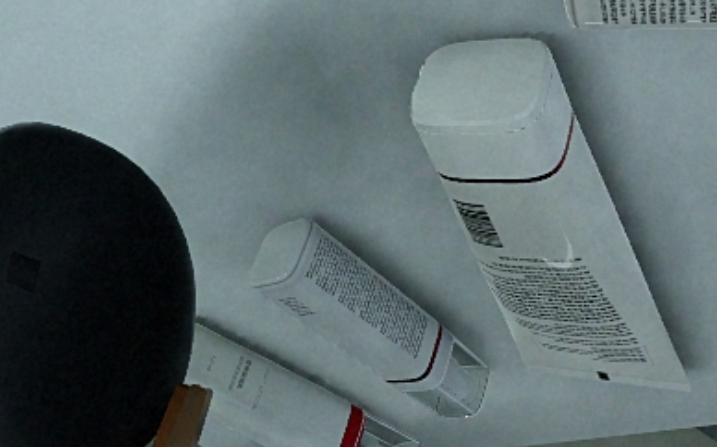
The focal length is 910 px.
Prompt: Tell me the distance from the viewpoint to point (494, 17).
Response: 9.4 inches

Prompt: Who is nearer to the camera, the black computer mouse at (78, 392) or point (222, 152)?
Response: The black computer mouse at (78, 392)

Prompt: Given point (281, 74) and the white bottle at (324, 272), return the one farther from the camera.
Response: The white bottle at (324, 272)

